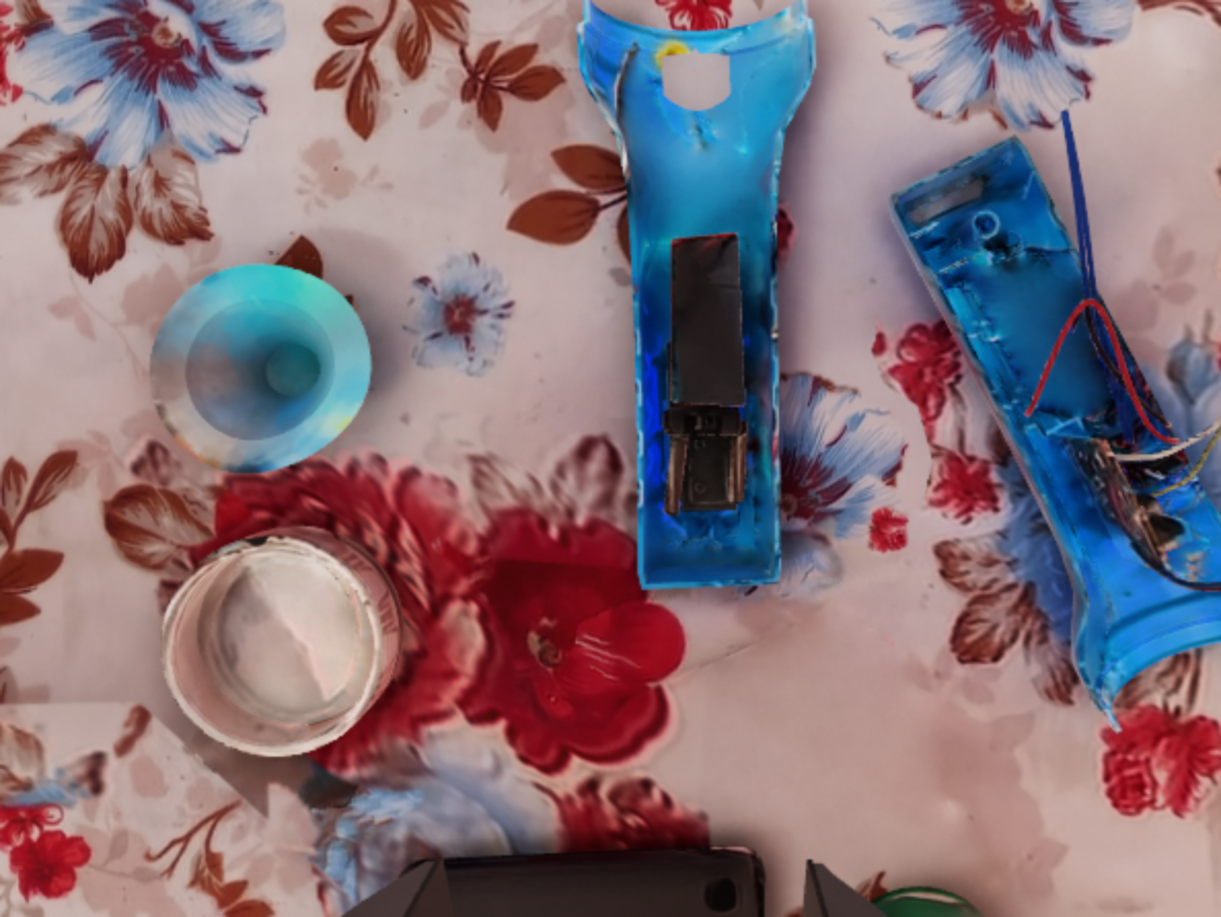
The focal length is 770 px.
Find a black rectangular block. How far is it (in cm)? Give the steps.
Pixel: (701, 377)
Edge pixels: (707, 234), (707, 404)
Apparent size = 404 - 234 = 170 px
Real size ≈ 4.2 cm
Depth = focal length * real size / apparent size = 770 * 4.2 / 170 = 19.0 cm
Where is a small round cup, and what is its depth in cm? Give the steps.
Pixel: (229, 340)
Edge pixels: (181, 444), (335, 290)
Apparent size = sqrt((335 - 181)^2 + (444 - 290)^2) = 218 px
Real size ≈ 5.7 cm
Depth = focal length * real size / apparent size = 770 * 5.7 / 218 = 20.1 cm
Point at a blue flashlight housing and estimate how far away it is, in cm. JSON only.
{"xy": [1185, 560], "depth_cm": 21.9}
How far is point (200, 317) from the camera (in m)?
0.200
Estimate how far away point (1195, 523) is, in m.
0.210
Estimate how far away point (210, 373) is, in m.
0.206
